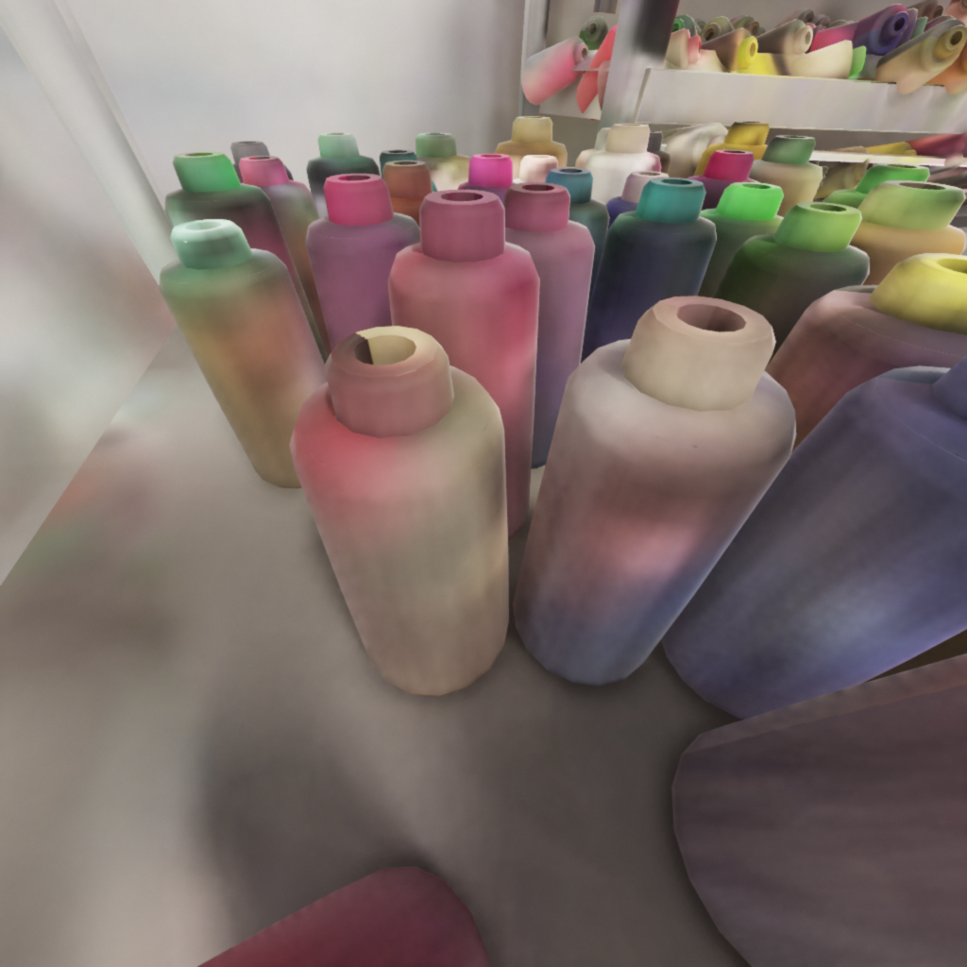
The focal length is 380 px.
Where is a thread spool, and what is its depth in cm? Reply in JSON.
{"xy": [416, 618], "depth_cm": 10.0}
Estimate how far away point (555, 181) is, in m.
0.194
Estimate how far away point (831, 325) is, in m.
0.118
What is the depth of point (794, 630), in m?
0.101
